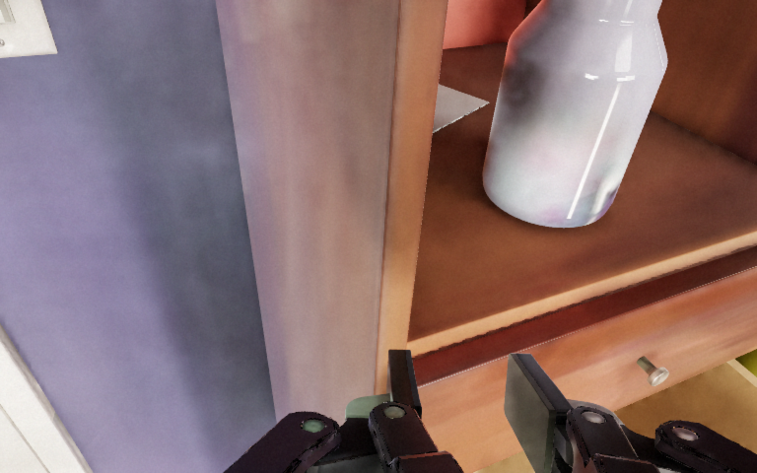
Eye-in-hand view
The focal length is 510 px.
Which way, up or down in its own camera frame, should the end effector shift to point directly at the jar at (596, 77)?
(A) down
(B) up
(B) up
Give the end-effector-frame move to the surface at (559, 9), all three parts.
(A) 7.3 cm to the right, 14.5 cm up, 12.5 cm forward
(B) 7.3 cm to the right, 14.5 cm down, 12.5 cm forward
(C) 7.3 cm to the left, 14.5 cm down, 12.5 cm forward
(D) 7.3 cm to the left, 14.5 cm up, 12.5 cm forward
(A) 7.3 cm to the right, 14.5 cm up, 12.5 cm forward
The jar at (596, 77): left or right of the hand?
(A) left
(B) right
(B) right
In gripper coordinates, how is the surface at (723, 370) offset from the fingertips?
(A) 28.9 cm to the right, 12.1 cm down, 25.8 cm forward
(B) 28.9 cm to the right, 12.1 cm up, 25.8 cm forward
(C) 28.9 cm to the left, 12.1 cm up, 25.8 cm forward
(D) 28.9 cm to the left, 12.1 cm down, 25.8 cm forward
(A) 28.9 cm to the right, 12.1 cm down, 25.8 cm forward
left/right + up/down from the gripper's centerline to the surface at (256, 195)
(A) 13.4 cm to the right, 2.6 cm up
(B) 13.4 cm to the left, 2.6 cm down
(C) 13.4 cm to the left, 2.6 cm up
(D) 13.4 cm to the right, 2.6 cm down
(C) 13.4 cm to the left, 2.6 cm up
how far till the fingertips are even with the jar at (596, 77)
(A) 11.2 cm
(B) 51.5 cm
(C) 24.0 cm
(A) 11.2 cm
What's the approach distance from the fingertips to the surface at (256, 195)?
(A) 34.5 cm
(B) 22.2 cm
(A) 34.5 cm
